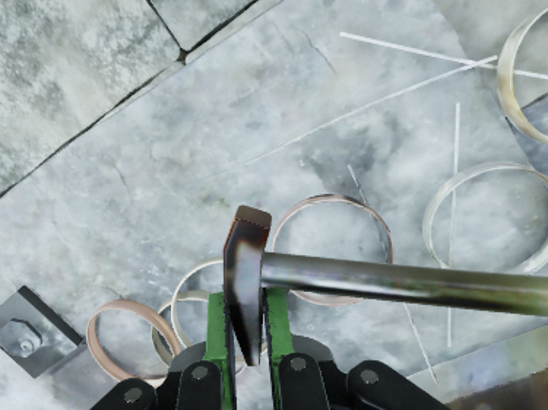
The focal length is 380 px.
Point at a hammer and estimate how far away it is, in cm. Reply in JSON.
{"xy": [244, 311], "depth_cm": 14.1}
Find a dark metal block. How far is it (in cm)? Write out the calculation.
Pixel: (43, 337)
Endpoints: (0, 305), (60, 360)
Size in the image = √((60 - 0)² + (360 - 305)²) = 81 px
Physical size ≈ 5.1 cm
Distance = focal length × physical size / size in the image = 380 × 5.1 / 81 = 23.9 cm
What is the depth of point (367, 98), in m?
0.175
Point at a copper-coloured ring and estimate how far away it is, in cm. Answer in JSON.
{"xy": [110, 369], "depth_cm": 23.9}
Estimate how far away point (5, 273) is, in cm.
23.7
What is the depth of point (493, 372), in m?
0.419
